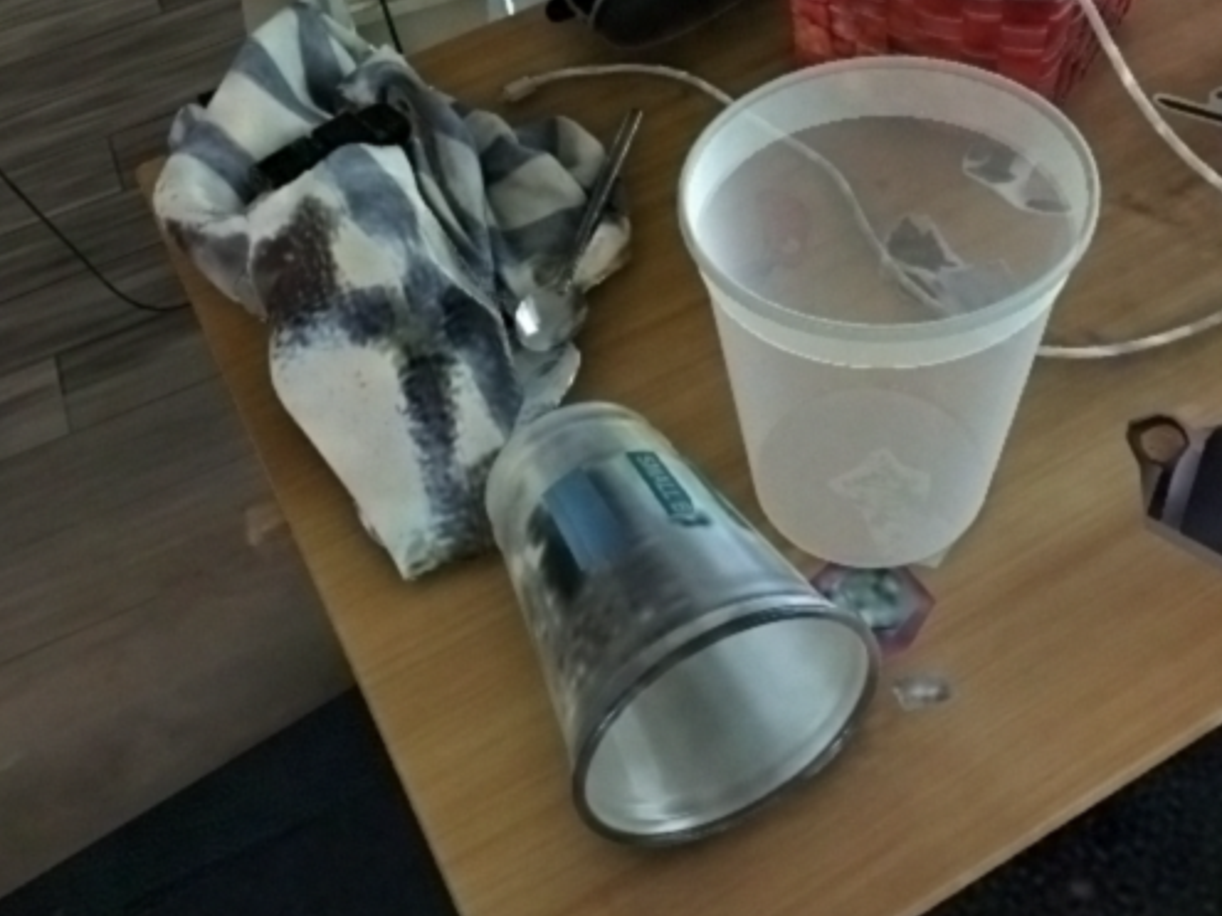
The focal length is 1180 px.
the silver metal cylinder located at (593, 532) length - 5.3 in
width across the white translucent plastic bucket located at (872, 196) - 4.3 in
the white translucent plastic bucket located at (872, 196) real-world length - 6.1 in
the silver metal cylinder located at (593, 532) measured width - 3.1 in
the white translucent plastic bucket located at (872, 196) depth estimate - 15.6 in
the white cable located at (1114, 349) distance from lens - 17.4 in
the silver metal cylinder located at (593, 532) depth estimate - 13.4 in
